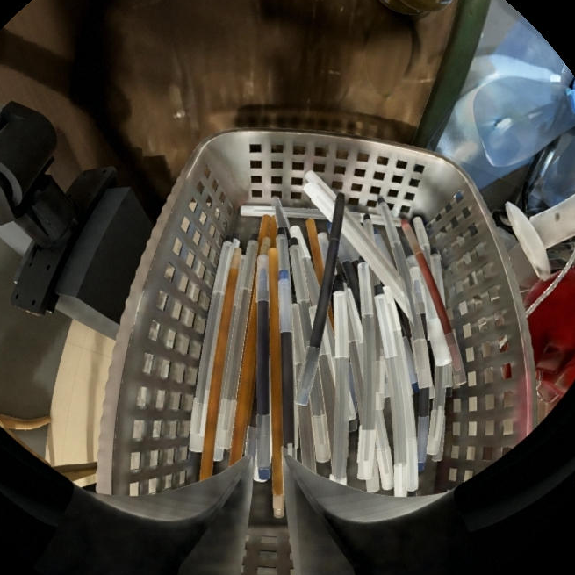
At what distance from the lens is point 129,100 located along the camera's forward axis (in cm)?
21.3

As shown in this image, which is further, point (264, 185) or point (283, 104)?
point (283, 104)

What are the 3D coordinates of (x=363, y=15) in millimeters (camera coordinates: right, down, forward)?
(77, -246, 128)

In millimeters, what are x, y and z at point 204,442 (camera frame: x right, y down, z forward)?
(-46, 90, 123)

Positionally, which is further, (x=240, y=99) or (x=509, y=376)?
(x=240, y=99)

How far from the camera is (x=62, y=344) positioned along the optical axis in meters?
0.78

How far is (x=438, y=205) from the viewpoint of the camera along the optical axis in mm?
186

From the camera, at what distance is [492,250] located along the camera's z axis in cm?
13.1

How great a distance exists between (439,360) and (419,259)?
0.08 metres

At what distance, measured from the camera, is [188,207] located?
14.1 cm

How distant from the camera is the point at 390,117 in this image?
23.0cm

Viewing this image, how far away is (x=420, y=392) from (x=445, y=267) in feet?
0.32

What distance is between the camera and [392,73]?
180 mm

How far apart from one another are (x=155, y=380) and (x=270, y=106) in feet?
0.94

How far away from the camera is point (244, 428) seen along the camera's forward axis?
13.1 cm

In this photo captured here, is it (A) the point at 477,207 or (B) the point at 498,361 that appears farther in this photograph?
(A) the point at 477,207

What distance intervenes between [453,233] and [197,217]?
0.622 ft
